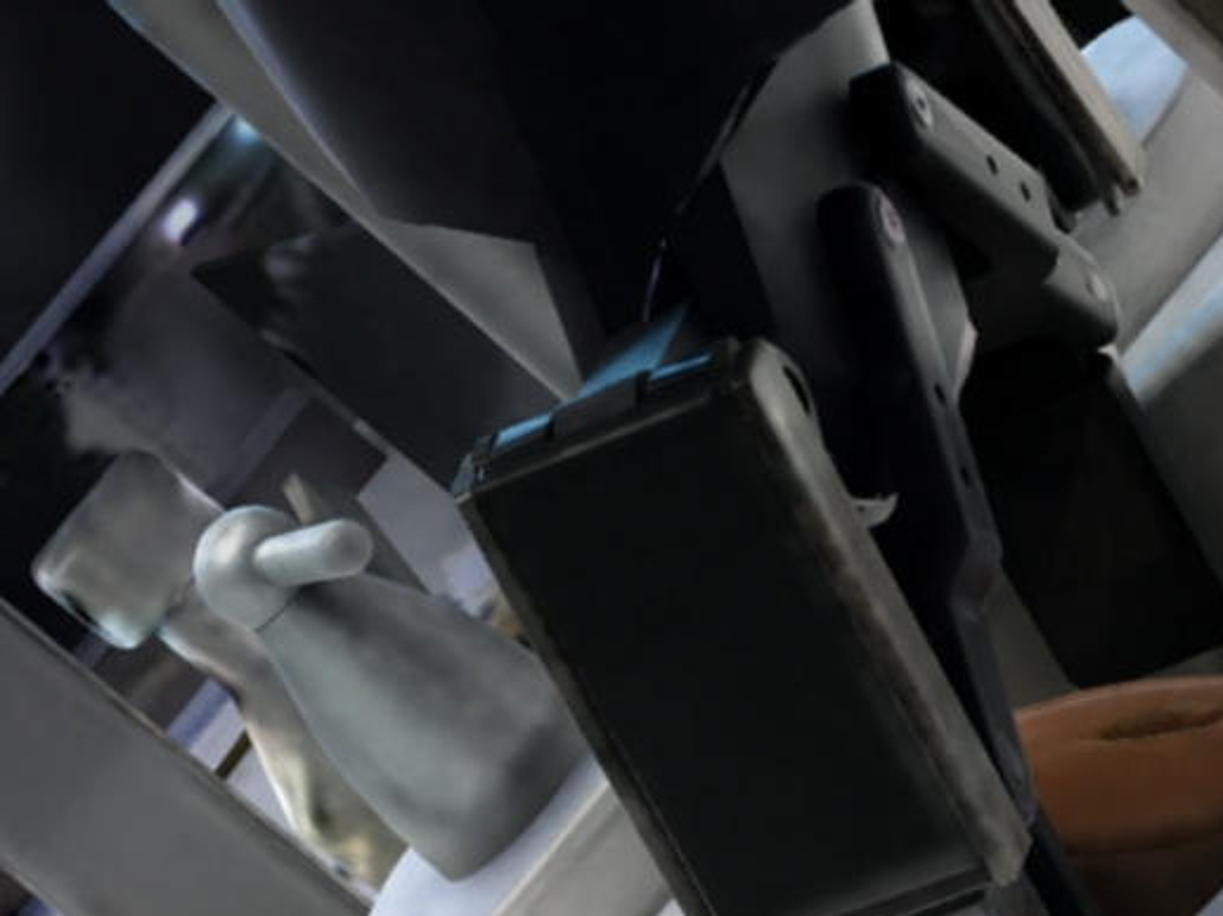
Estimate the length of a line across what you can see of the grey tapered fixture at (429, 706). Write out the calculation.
True size ≈ 5.3 cm
Edge pixels: (234, 511), (539, 816)
Apparent size = sqrt((539 - 234)^2 + (816 - 511)^2) = 431 px
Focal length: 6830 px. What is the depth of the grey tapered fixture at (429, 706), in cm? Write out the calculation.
Depth = focal length * true size / apparent size = 6830 * 5.3 / 431 = 84.0 cm
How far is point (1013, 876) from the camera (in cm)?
66.6
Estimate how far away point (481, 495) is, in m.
0.660
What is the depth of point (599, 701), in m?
0.666
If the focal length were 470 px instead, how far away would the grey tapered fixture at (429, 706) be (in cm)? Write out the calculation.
Depth = focal length * true size / apparent size = 470 * 5.3 / 431 = 5.8 cm
